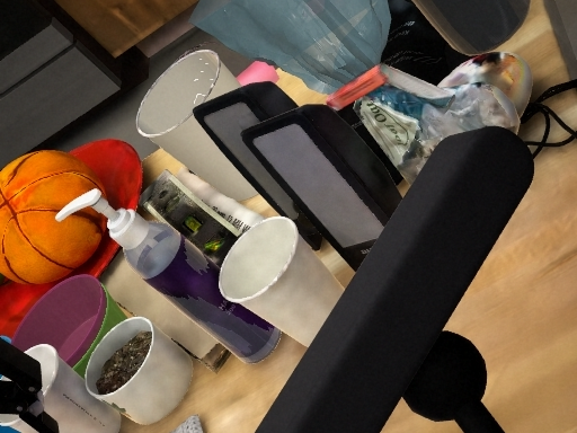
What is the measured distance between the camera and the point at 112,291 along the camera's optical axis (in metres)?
1.365

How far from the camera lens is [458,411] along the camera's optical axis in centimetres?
51.3

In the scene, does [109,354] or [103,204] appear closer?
[103,204]

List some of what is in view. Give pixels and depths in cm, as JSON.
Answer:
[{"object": "white paper cup", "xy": [291, 297], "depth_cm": 108.4}, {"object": "black framed panel", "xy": [351, 183], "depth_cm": 106.2}, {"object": "small white bowl", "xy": [161, 398], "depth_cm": 119.4}, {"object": "black cable", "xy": [541, 144], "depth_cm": 109.3}, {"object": "pump bottle", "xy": [165, 249], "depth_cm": 108.9}]

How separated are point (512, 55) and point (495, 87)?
0.073 metres

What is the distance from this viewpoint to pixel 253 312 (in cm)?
114.7

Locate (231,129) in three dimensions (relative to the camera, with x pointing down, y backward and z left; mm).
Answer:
(-69, -1125, 45)

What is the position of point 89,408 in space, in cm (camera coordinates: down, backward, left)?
(16.5, -121.4, 17.1)

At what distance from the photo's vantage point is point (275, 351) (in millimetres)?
1165

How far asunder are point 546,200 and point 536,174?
0.102 feet

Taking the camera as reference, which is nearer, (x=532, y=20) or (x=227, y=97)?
(x=227, y=97)

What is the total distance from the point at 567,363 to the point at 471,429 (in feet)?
1.513

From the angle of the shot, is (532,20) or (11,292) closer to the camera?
(532,20)

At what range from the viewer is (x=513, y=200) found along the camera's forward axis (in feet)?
1.707

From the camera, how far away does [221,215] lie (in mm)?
1318

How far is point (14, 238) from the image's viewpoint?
1.386 m

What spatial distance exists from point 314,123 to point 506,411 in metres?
0.249

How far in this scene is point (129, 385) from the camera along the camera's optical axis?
117.4cm
